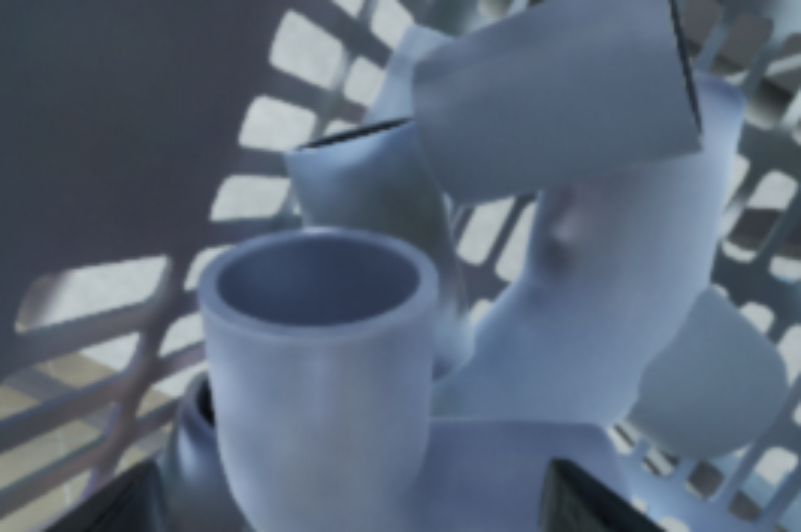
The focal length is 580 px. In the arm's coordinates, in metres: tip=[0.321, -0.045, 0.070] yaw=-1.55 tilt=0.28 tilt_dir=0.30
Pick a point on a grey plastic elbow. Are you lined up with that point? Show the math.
Grey plastic elbow: at (364, 430)
Spot straight below the gripper: (354, 462)
Error right in the image ≈ 0.001 m
Error up in the image ≈ 0.007 m
Image right, in the arm's axes = (cos(yaw), sin(yaw)) = (cos(-1.55), sin(-1.55)) = (0.021, -1.000)
Image up, in the arm's axes = (-sin(yaw), cos(yaw)) = (1.000, 0.021)
Move = error right × image right + error up × image up = 0.001 × (0.021, -1.000) + 0.007 × (1.000, 0.021) = (0.007, -0.001) m
New position = tip + move = (0.321, -0.045) + (0.007, -0.001) = (0.328, -0.046) m
Length of the move = √(0.007² + (-0.001)²) = 0.007 m
Lined up (within 0.02 m)? 0.007 < 0.02, so yes
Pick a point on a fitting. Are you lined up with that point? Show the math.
Fitting: at (536, 95)
Spot straight below the gripper: (354, 462)
Error right in the image ≈ 0.035 m
Error up in the image ≈ 0.069 m
Image right, in the arm's axes = (cos(yaw), sin(yaw)) = (cos(-1.55), sin(-1.55)) = (0.021, -1.000)
Image up, in the arm's axes = (-sin(yaw), cos(yaw)) = (1.000, 0.021)
Move = error right × image right + error up × image up = 0.035 × (0.021, -1.000) + 0.069 × (1.000, 0.021) = (0.070, -0.034) m
New position = tip + move = (0.321, -0.045) + (0.070, -0.034) = (0.391, -0.079) m
Length of the move = √(0.070² + (-0.034)²) = 0.078 m
Lined up (within 0.02 m)? 0.078 ≥ 0.02, so no
